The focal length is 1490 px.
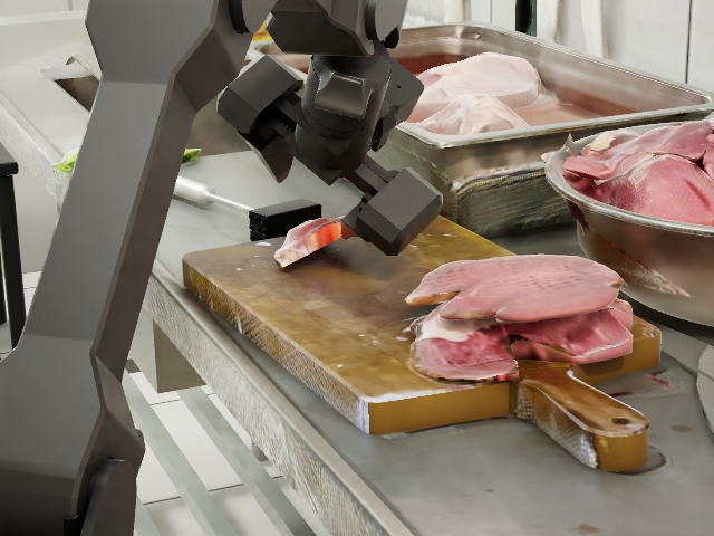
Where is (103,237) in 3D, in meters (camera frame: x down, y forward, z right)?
(-0.014, 0.680, -0.116)

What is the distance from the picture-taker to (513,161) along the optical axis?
1.316 meters

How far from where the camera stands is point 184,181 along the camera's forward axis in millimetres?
1459

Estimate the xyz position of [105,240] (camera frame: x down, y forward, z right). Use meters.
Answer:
(-0.012, 0.679, -0.115)

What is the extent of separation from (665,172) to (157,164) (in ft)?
1.805

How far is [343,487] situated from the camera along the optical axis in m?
0.860

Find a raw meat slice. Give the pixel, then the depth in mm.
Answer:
(311, 236), 1179 mm

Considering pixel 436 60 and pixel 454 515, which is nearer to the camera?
pixel 454 515

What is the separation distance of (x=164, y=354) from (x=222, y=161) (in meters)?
0.233

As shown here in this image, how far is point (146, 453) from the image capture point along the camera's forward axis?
2935 mm

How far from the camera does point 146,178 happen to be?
69.2 centimetres

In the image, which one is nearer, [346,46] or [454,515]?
[454,515]

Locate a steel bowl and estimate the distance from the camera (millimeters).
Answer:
(650,252), 1069 millimeters

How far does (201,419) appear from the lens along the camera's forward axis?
2.490m

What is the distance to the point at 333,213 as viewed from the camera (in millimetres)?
1416

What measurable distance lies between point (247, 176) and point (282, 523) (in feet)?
2.415

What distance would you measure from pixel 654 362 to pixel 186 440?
2.039m

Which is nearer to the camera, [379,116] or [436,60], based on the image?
[379,116]

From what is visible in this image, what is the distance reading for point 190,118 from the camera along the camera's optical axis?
73.6cm
